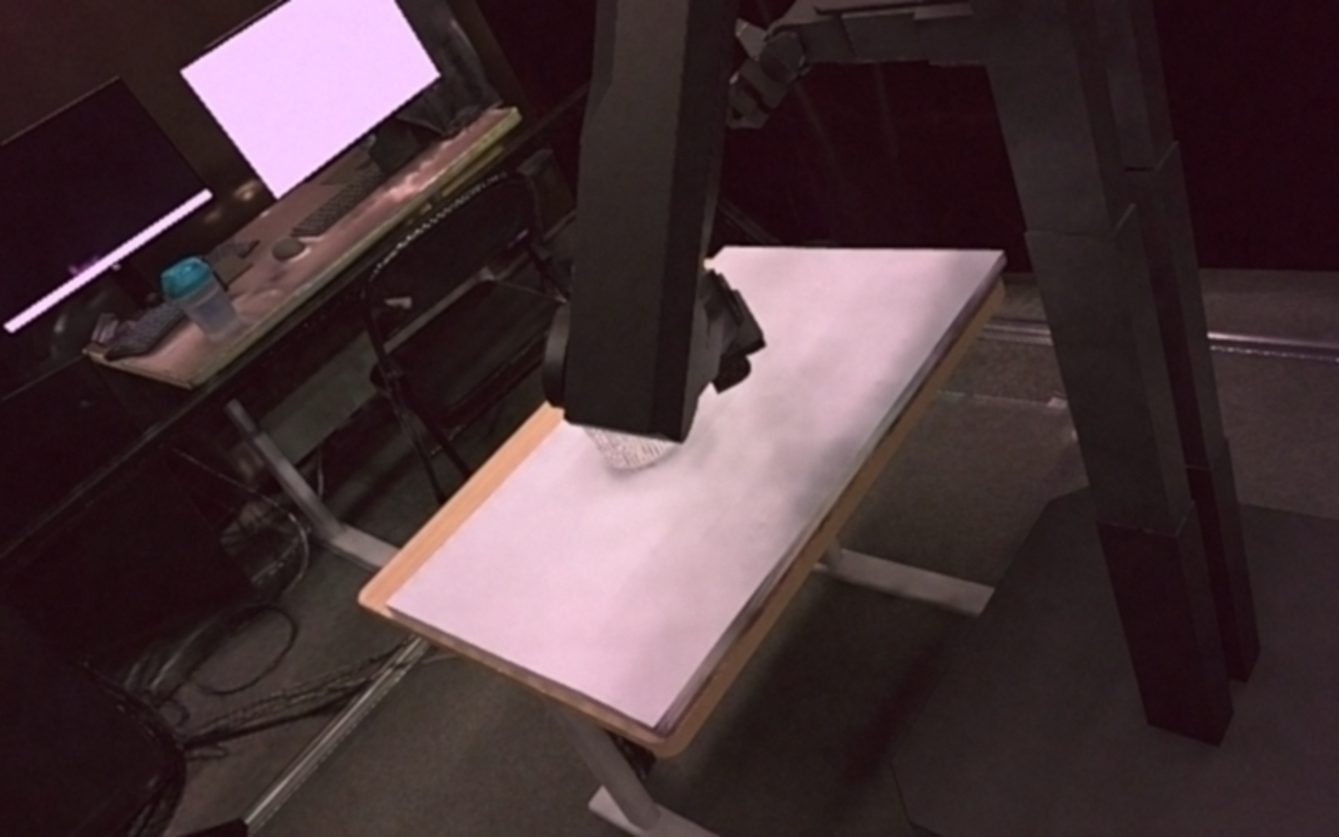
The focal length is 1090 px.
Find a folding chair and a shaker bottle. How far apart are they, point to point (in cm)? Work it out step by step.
Folding chair: at (473, 381), depth ≈ 229.5 cm
Shaker bottle: at (182, 288), depth ≈ 207.2 cm
Gap in the image plane ≈ 54.0 cm
Depth gap = 229.5 - 207.2 = 22.3 cm
Straight-line distance = √(gap in the image plane² + depth gap²) = √(54.0² + 22.3²) = 58.4 cm
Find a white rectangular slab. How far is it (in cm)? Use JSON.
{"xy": [577, 562], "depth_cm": 132.3}
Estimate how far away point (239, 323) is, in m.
2.166
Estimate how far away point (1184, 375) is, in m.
1.032
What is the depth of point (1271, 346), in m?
1.997
